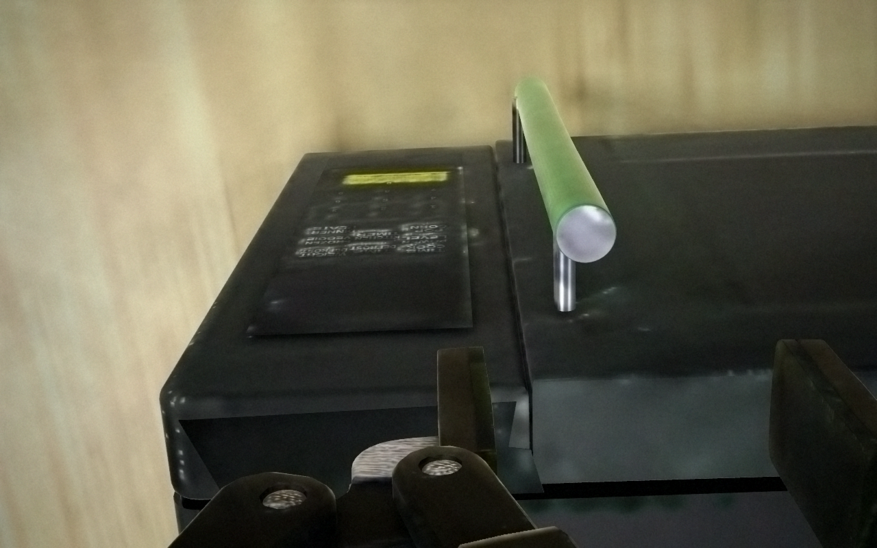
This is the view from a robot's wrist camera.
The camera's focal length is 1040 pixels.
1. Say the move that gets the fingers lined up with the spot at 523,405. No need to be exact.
0 inches to the left and 1 inch down, roughly.
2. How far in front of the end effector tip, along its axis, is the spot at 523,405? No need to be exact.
Something like 2 inches.
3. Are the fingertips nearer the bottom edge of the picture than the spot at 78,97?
Yes.
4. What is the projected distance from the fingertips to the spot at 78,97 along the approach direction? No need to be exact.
Estimated 12 inches.
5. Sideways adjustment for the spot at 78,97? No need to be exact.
It comes to 8 inches to the left.
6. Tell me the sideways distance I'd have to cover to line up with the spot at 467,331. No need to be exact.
Looks like 1 inch to the left.
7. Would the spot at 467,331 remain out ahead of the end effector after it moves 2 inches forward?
Yes.
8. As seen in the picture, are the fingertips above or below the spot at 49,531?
The fingertips appear above the spot at 49,531 in the picture.
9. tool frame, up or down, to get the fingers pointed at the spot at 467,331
For pointing at the spot at 467,331, the required vertical shift in the gripper's own frame is down.
